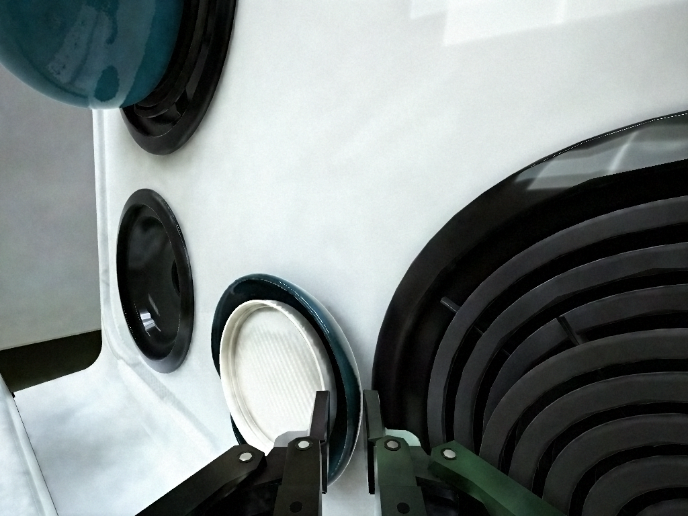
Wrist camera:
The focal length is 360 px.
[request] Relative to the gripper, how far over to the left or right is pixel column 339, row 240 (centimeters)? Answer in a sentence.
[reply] To line the gripper up with pixel column 339, row 240, it needs to move 0.3 centimetres to the left.
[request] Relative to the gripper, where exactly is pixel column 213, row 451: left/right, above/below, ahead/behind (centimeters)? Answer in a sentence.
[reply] Getting the fingertips onto pixel column 213, row 451 requires moving 11.2 centimetres to the left, 11.1 centimetres down and 12.8 centimetres forward.
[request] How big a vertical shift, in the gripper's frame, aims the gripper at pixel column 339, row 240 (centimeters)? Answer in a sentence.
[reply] In the wrist view, the vertical jog that puts the tool tip in line with pixel column 339, row 240 is 7.6 centimetres up.
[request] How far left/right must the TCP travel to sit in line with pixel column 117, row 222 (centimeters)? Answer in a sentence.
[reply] Relative to the jaws, the side-to-side position of pixel column 117, row 222 is 27.3 centimetres to the left.
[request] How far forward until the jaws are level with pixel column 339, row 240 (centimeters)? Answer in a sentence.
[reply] Depth-wise, along the approach, pixel column 339, row 240 lies in front of the fingers by 3.9 centimetres.
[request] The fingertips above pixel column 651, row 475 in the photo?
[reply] Yes.
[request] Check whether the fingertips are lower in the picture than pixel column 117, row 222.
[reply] Yes.
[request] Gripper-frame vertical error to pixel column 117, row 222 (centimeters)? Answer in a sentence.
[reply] The gripper-frame vertical offset from the gripper line to pixel column 117, row 222 comes out to 8.1 centimetres up.
